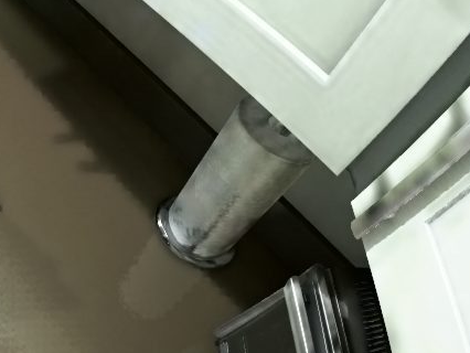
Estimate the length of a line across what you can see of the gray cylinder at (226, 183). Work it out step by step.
True span ≈ 12.7 cm
Edge pixels: (201, 160), (261, 216)
Span in pixels = √((261 - 201)² + (216 - 160)²) = 82 px
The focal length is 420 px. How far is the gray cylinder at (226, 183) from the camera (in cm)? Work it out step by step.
Distance = focal length × true span / span in pixels = 420 × 12.7 / 82 = 65.0 cm
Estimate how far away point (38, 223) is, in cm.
66.9
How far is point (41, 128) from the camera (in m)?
0.797
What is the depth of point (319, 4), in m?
0.295
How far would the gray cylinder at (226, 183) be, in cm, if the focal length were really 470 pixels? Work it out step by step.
Distance = focal length × true span / span in pixels = 470 × 12.7 / 82 = 72.8 cm
